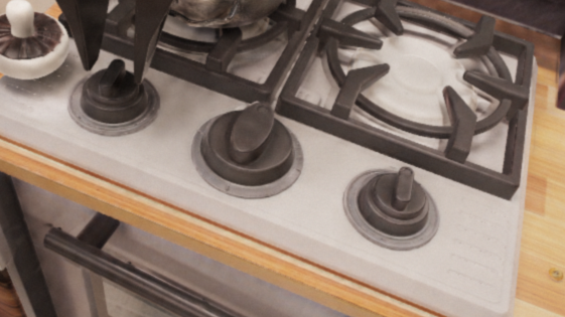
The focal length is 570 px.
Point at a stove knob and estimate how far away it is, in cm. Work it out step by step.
Position in the image: (113, 92)
Opposite edges: (93, 74), (132, 119)
Apparent size = √((132 - 93)² + (119 - 74)²) = 60 px
Physical size ≈ 3.2 cm
Depth = focal length · physical size / apparent size = 570 · 3.2 / 60 = 30.4 cm
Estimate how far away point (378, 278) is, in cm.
27.0
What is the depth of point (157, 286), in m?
0.321
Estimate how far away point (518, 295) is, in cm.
28.4
